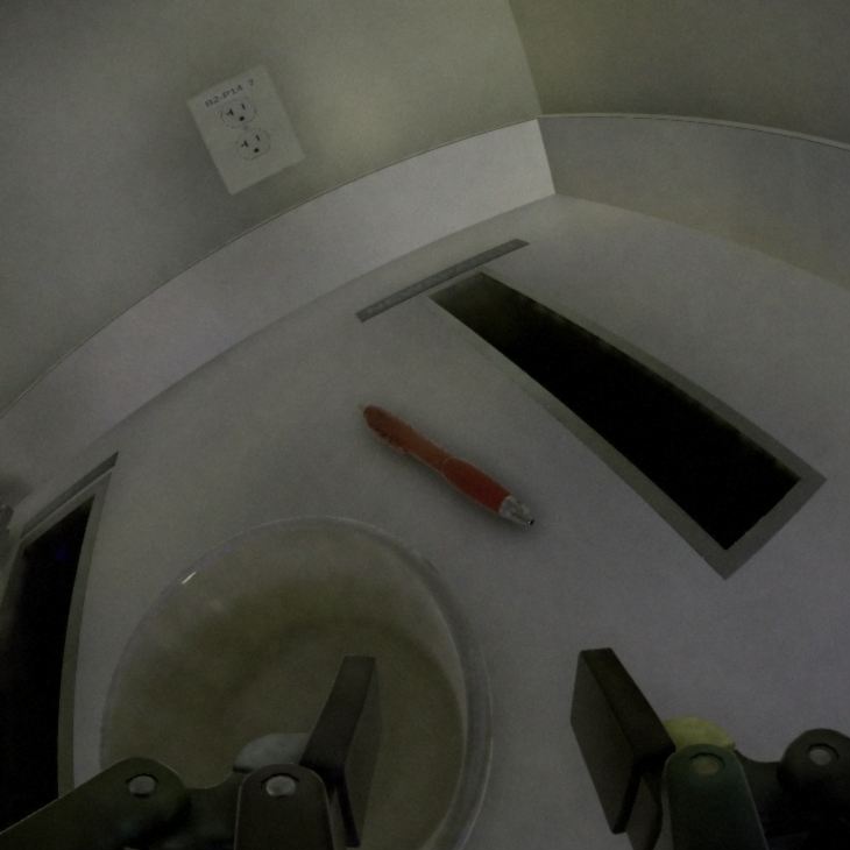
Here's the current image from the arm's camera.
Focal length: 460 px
In which direction and by how much should the end effector translate sideways to align with the surface at [35, 668]? Answer: Left 38 cm
Which lies nearer to the arm's fingertips, the red pen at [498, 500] or the surface at [484, 801]? Answer: The surface at [484, 801]
How far apart sideways are the gripper tips and the surface at [809, 254], and in what direction? Answer: Right 26 cm
Does the TCP fall short of the surface at [809, 254] after 7 cm along its heading? Answer: Yes
How far above or below the gripper's pointing line is the surface at [35, 668] in the wrist camera image? Answer: Down 16 cm
Forward gap along the approach axis between gripper tips and the surface at [35, 668]? Answer: ~16 cm
